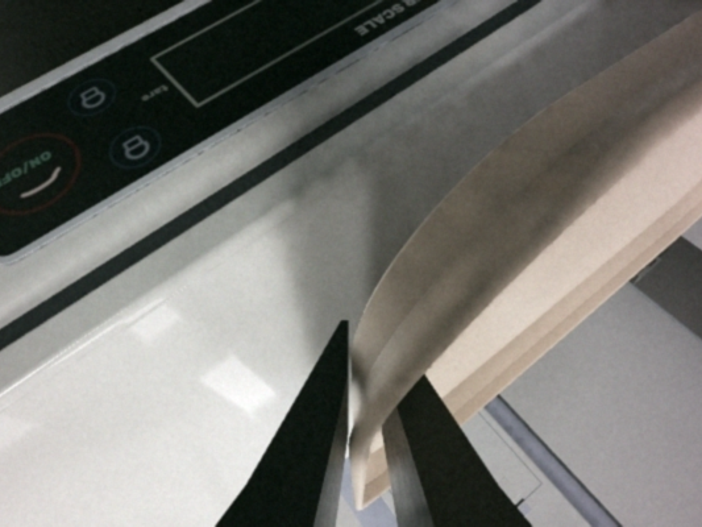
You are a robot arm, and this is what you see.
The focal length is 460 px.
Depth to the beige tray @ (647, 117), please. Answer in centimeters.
About 4.7 centimeters.
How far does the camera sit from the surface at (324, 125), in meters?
0.112 meters, roughly.
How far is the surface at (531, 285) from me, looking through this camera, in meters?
Close to 0.174 meters.
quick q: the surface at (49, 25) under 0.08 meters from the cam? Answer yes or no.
No
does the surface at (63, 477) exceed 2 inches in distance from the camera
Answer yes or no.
Yes
